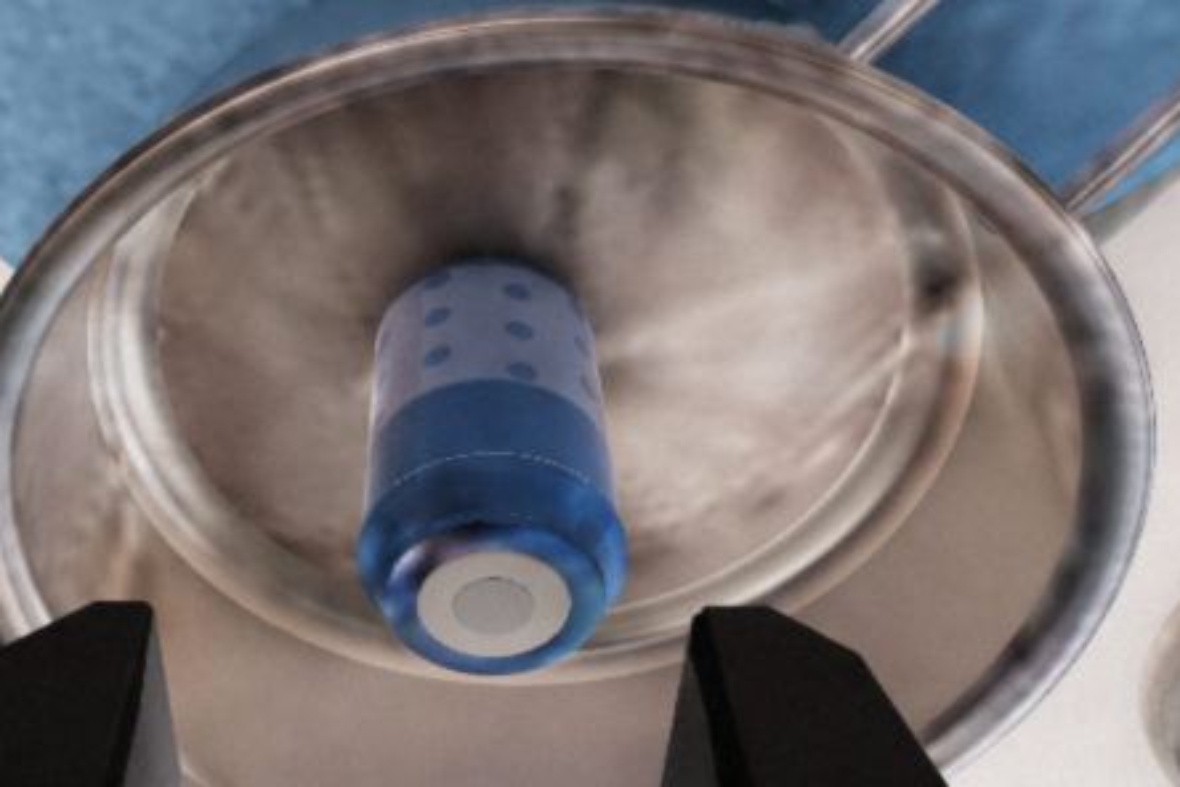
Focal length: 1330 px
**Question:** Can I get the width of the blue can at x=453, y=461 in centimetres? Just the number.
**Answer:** 2.0

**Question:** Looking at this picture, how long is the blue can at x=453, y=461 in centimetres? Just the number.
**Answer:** 3.8

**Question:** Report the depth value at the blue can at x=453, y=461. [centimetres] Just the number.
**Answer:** 10.2

